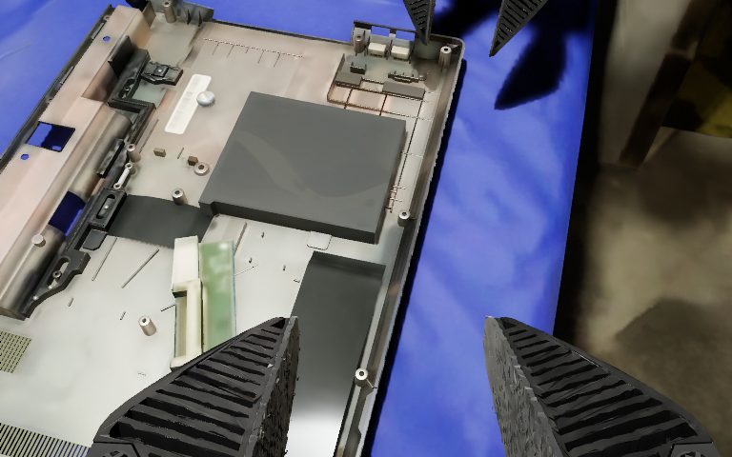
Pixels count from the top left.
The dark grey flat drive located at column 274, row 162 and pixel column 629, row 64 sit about 94.0 cm from each other.
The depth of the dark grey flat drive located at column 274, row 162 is 39.8 cm.
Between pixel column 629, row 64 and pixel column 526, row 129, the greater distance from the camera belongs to pixel column 629, row 64.
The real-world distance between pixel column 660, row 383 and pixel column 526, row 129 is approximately 83.2 cm.
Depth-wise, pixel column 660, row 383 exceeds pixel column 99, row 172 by 71.3 cm.
